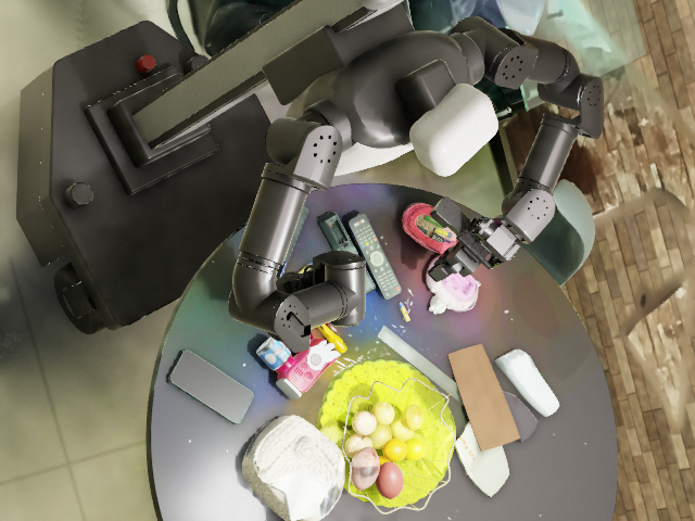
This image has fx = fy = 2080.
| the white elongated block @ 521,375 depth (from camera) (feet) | 14.8 |
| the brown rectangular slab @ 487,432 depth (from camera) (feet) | 14.6 |
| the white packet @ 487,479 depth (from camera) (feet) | 14.6 |
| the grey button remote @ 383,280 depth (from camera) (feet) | 14.5 |
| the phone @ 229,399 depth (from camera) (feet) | 13.8 |
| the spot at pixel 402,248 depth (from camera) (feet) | 14.7 |
